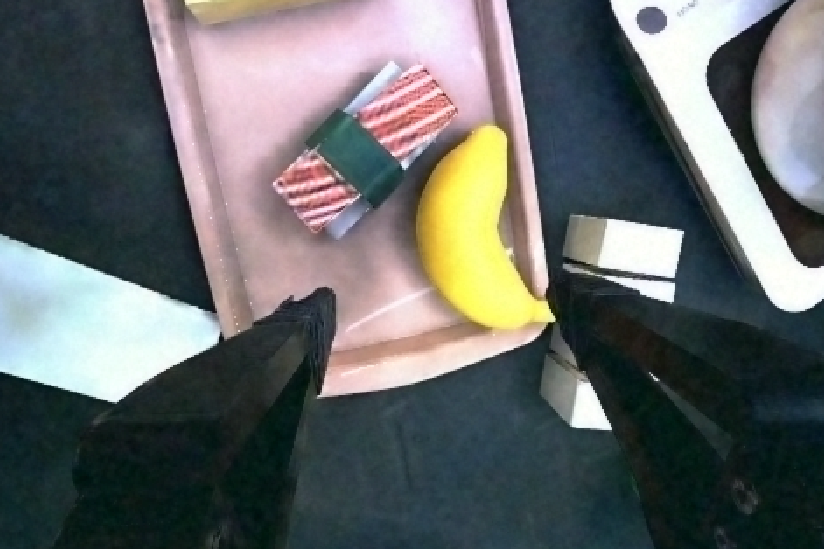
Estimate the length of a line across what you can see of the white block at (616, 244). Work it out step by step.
Real span ≈ 5.0 cm
Opposite edges: (565, 236), (678, 254)
Span in the image = √((678 - 565)² + (254 - 236)²) = 114 px
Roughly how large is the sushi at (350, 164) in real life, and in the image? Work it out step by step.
Real span ≈ 7.6 cm
Opposite edges: (299, 216), (435, 80)
Span in the image = √((435 - 299)² + (216 - 80)²) = 192 px
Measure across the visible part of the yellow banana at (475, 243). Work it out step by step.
Real span ≈ 8.0 cm
Opposite edges: (451, 151), (498, 328)
Span in the image = √((498 - 451)² + (328 - 151)²) = 183 px
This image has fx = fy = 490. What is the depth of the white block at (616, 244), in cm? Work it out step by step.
Distance = focal length × real span / span in the image = 490 × 5.0 / 114 = 21.5 cm
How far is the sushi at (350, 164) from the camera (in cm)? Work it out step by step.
Distance = focal length × real span / span in the image = 490 × 7.6 / 192 = 19.4 cm
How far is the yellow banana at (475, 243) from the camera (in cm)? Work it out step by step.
Distance = focal length × real span / span in the image = 490 × 8.0 / 183 = 21.4 cm
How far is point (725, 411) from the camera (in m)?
0.078
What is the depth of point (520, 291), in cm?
21.6
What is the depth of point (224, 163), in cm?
21.9
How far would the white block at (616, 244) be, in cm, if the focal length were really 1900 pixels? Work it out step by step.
Distance = focal length × real span / span in the image = 1900 × 5.0 / 114 = 83.3 cm
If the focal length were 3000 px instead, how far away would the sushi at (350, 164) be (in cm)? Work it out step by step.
Distance = focal length × real span / span in the image = 3000 × 7.6 / 192 = 118.8 cm
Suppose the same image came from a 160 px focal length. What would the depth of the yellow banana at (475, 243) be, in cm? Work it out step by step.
Distance = focal length × real span / span in the image = 160 × 8.0 / 183 = 7.0 cm
